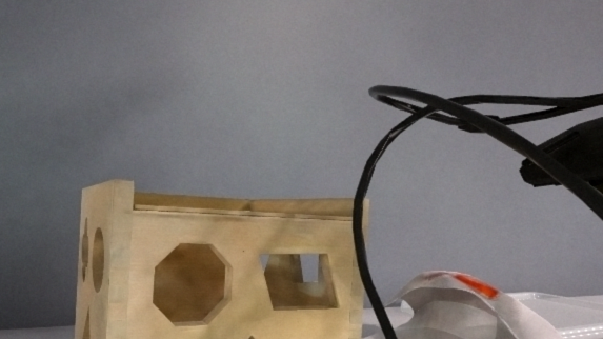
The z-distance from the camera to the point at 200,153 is 54.1 centimeters.
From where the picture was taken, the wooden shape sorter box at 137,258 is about 19.3 centimeters away.
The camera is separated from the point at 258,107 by 58.9 centimeters.
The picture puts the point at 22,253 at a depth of 42.5 centimeters.
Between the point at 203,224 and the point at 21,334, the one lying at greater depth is the point at 21,334.
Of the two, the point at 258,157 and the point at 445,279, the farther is the point at 258,157.
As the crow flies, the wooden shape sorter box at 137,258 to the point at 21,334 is 31.3 centimeters.
